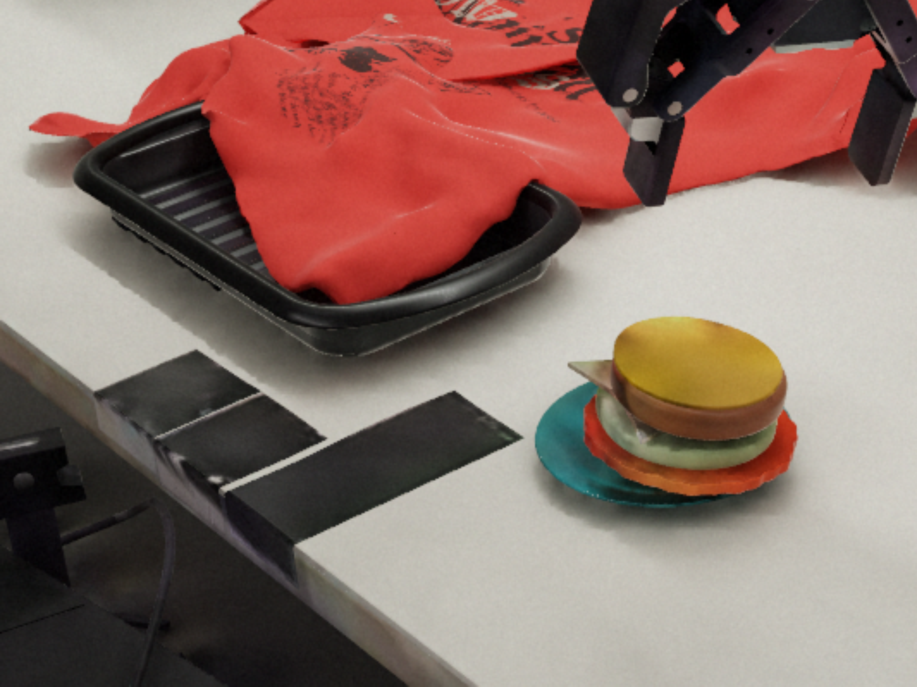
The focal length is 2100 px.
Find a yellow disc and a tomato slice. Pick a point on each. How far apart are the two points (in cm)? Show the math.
Yellow disc: pixel (682, 355), depth: about 78.1 cm
Tomato slice: pixel (721, 484), depth: about 76.1 cm
Difference in the image plane: about 4.8 cm
Depth difference = 78.1 - 76.1 = 2.0 cm
Straight-line distance = sqrt(difference in the image plane^2 + depth difference^2) = sqrt(4.8^2 + 2.0^2) = 5.2 cm
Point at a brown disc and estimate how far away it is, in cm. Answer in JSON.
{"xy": [744, 427], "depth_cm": 75.7}
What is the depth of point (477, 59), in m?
1.13
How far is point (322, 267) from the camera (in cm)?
91.2
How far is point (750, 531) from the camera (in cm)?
76.7
